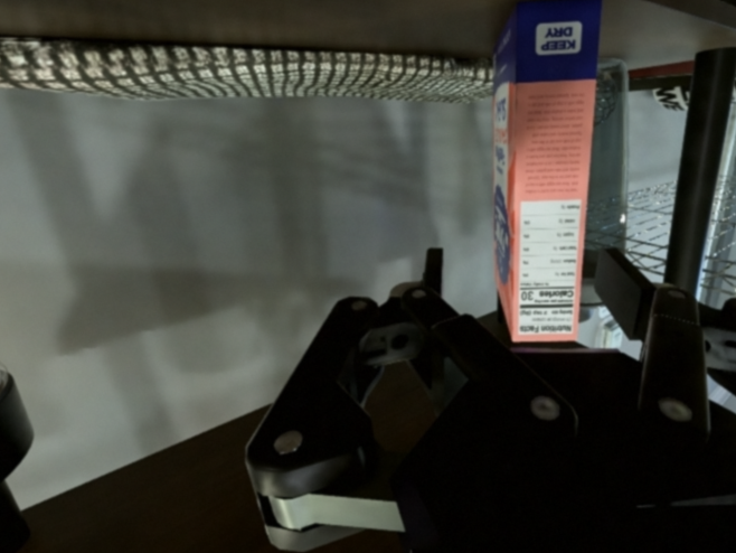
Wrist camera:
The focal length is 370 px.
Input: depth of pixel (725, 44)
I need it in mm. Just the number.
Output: 201
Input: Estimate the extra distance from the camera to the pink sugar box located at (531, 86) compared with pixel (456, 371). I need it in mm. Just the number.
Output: 45
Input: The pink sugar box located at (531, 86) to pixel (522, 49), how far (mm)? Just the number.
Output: 16
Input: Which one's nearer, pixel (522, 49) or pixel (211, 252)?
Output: pixel (522, 49)
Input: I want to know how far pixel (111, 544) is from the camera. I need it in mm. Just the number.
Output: 339
